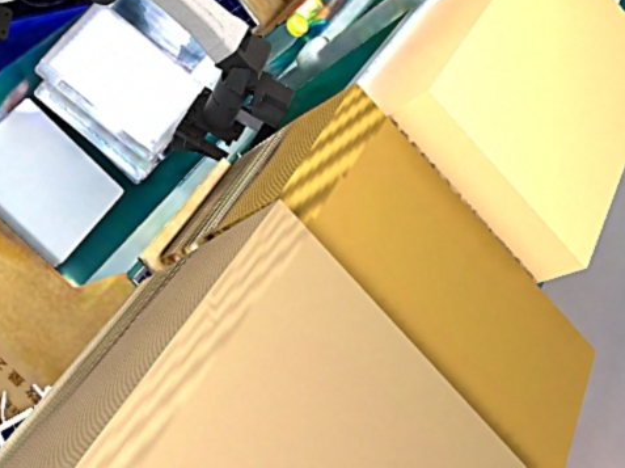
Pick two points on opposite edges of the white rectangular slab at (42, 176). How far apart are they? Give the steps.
Physical size ≈ 18.8 cm
Endpoints: (1, 220), (75, 143)
Size in pixels = sqrt((75 - 1)^2 + (220 - 143)^2) = 107 px
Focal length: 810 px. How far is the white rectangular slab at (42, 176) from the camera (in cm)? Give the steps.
Depth = focal length * physical size / size in pixels = 810 * 18.8 / 107 = 142.3 cm
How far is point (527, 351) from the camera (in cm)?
87.3
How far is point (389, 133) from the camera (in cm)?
89.3
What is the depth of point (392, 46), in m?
1.300
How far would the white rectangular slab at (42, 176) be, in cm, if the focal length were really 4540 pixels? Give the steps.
Depth = focal length * physical size / size in pixels = 4540 * 18.8 / 107 = 797.7 cm
